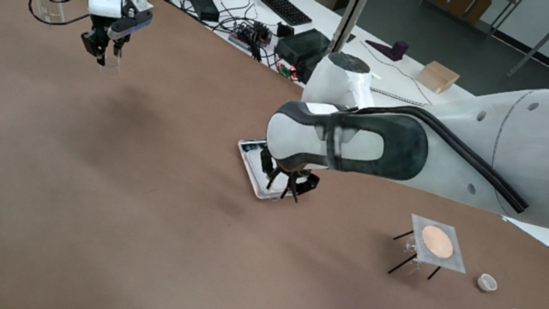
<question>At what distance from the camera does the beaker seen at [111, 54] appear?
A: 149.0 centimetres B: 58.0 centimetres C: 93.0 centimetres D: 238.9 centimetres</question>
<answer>C</answer>
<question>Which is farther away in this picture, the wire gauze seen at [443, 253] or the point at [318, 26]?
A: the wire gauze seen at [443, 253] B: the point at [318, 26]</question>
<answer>B</answer>
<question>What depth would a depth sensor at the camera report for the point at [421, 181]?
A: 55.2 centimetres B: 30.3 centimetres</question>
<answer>B</answer>
